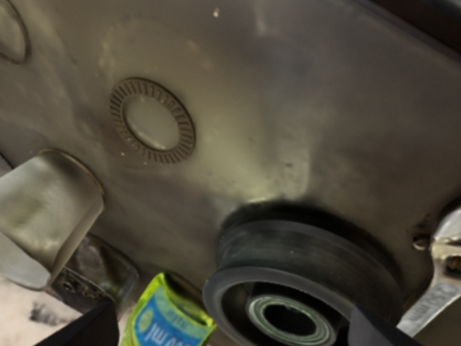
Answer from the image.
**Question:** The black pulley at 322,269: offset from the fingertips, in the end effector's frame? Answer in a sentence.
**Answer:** Move the gripper 5.2 centimeters to the right, 5.5 centimeters down and 10.7 centimeters forward.

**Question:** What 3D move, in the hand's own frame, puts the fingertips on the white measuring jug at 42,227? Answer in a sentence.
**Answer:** Move 14.3 centimeters to the left, 5.6 centimeters down and 15.8 centimeters forward.

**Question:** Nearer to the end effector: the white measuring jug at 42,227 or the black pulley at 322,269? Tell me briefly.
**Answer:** The black pulley, it's closer.

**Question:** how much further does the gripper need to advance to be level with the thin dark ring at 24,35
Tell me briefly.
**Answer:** 18.2 centimeters or so.

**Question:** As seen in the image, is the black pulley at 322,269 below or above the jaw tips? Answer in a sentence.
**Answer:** In the image, the black pulley at 322,269 is above the jaw tips.

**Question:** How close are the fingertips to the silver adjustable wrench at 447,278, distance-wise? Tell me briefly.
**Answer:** 17.8 centimeters in a straight line.

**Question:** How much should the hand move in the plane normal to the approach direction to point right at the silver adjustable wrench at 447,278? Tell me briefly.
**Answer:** It's 12.8 centimeters to the right and 6.1 centimeters down.

